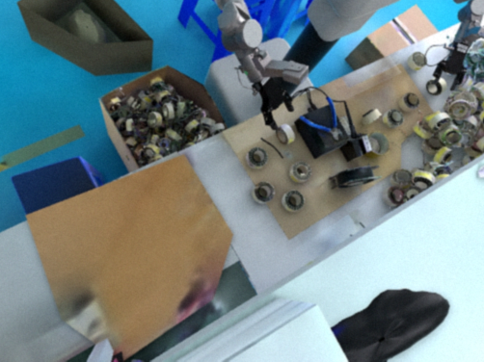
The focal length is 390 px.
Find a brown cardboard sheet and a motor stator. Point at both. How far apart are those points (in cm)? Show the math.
Brown cardboard sheet: at (150, 229), depth ≈ 117.4 cm
Motor stator: at (408, 183), depth ≈ 132.6 cm
Gap across the image ≈ 87.1 cm
Depth gap = 132.6 - 117.4 = 15.2 cm
Distance = √(gap across the image² + depth gap²) = √(87.1² + 15.2²) = 88.4 cm
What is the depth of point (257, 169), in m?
1.292
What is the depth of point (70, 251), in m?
1.115
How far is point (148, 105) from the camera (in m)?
1.752
